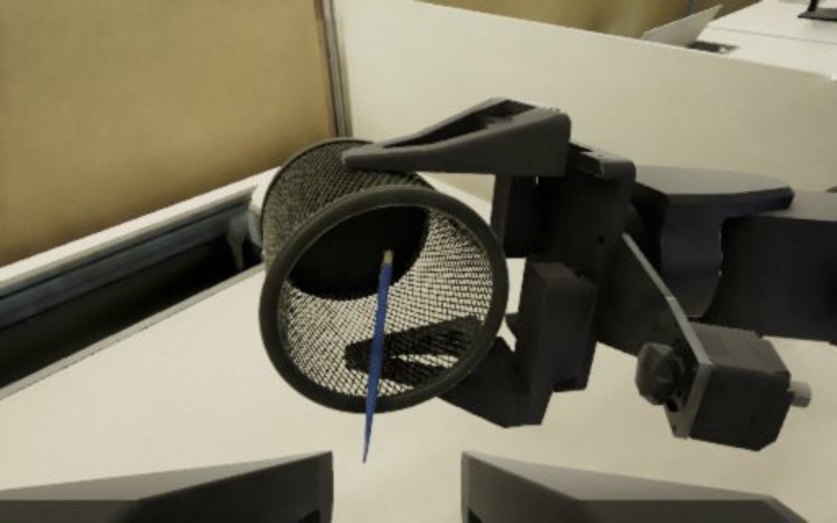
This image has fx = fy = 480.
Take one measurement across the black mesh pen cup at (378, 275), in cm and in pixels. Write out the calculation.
Real size ≈ 8.3 cm
Edges: (264, 273), (509, 278)
Size in the image = √((509 − 264)² + (278 − 273)²) = 245 px
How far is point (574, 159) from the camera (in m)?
0.202
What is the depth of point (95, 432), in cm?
31.9
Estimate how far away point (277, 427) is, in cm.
32.1
